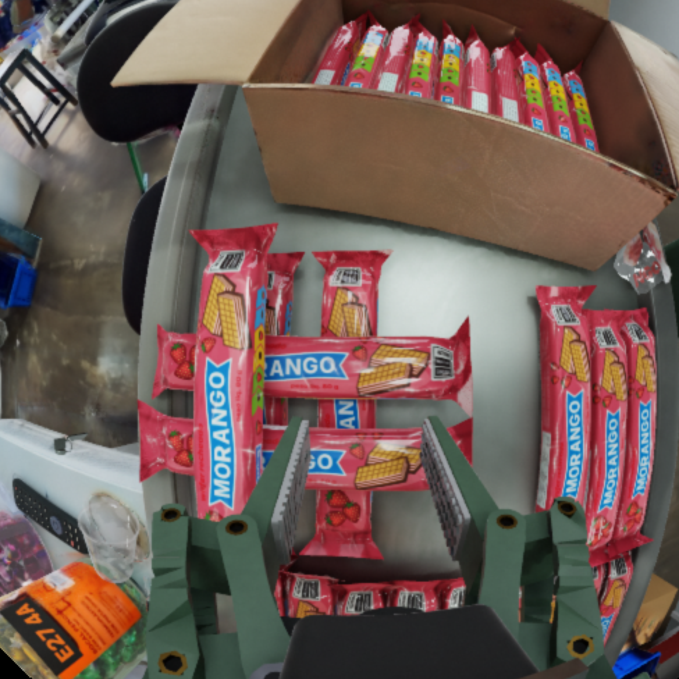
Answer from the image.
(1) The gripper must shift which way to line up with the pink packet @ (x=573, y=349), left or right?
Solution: Right
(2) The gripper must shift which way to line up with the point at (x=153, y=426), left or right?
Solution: Left
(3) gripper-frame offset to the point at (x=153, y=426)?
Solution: 15.7 cm to the left; 3.6 cm down; 5.7 cm forward
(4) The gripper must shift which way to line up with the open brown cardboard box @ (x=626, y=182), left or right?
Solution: Right
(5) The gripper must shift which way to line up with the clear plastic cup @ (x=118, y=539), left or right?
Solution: Left
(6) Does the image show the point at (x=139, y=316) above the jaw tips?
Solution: Yes
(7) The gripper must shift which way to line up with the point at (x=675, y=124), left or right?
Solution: Right
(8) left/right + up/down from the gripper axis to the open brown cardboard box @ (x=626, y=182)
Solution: 17.4 cm to the right; 14.1 cm up
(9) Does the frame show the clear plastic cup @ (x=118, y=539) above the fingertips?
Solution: No
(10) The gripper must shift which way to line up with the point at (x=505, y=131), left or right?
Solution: Right
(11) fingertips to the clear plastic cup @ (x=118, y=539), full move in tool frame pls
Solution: 27.7 cm to the left; 21.6 cm down; 7.3 cm forward
